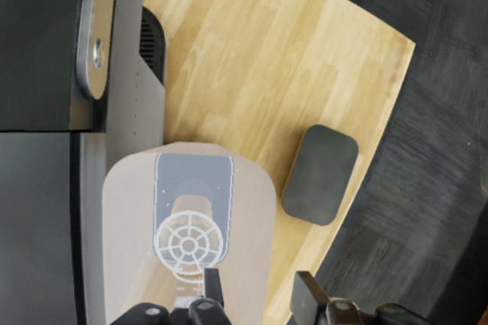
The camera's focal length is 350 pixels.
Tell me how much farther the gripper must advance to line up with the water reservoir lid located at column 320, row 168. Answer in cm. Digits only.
25.3
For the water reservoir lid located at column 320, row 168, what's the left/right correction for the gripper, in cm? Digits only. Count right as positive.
12.1
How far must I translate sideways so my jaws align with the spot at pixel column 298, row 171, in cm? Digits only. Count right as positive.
9.3
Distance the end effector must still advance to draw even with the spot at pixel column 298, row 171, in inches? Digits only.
10.0
